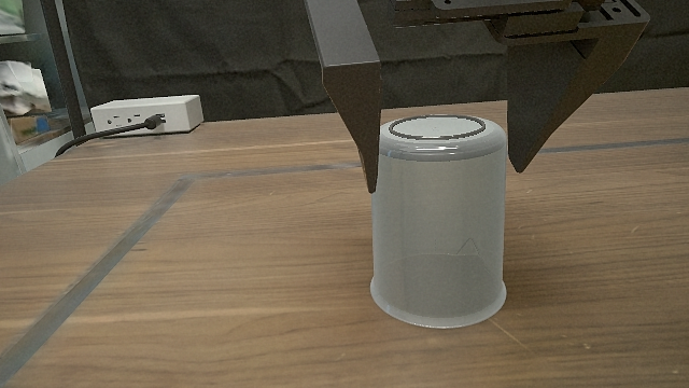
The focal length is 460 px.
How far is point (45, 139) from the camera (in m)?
1.655
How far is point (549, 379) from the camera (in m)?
0.198
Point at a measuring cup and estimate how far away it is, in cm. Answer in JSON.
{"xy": [447, 177], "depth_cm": 20.7}
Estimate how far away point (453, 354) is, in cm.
21.7
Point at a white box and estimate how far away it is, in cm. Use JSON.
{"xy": [143, 110], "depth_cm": 66.7}
